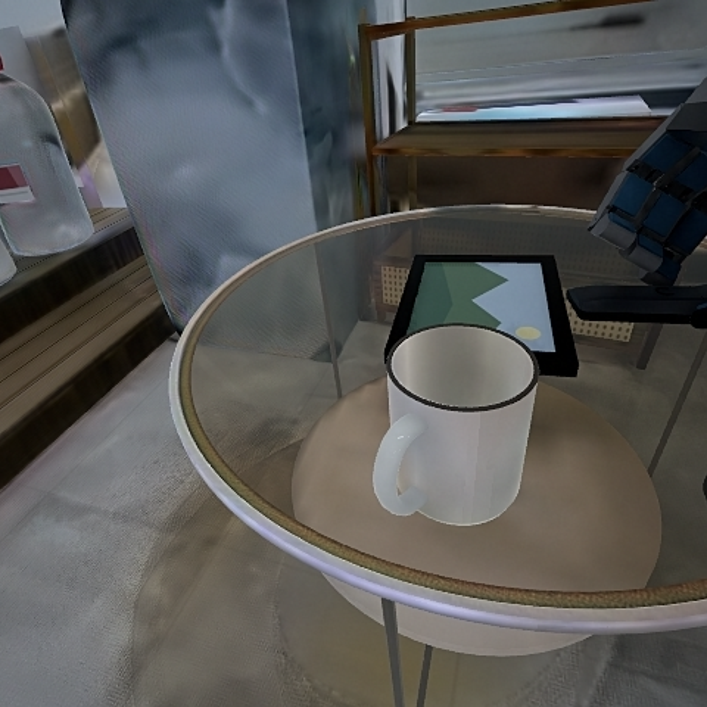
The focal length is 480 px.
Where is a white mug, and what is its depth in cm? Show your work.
Position in the image: (473, 395)
Opposite edges: (436, 521), (470, 324)
Span in the image = sqrt((470 - 436)**2 + (521 - 324)**2) = 200 px
Real span ~ 11.7 cm
Distance from the camera = focal length * real span / span in the image = 480 * 11.7 / 200 = 28.1 cm
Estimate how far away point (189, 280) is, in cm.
121.2
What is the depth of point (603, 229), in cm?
38.9
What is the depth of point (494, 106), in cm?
146.2
